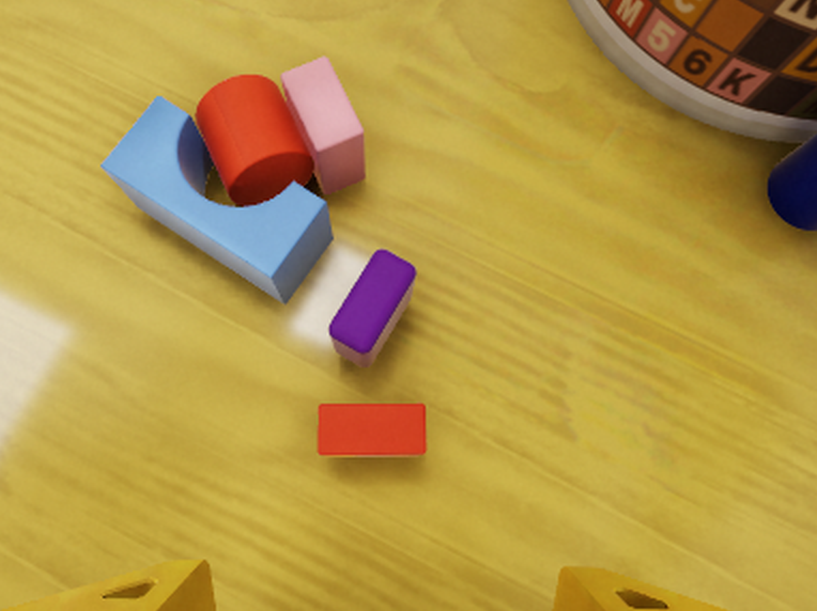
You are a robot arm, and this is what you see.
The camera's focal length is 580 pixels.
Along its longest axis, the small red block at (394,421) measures 2.9 cm.
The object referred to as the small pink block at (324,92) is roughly 3.9 cm long.
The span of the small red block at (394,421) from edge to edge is 1.4 cm.
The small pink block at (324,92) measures 1.8 cm across.
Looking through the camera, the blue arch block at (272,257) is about 16.2 cm away.
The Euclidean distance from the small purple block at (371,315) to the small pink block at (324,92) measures 6.9 cm.
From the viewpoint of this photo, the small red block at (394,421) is 15.5 cm away.
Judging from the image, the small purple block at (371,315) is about 3.5 cm long.
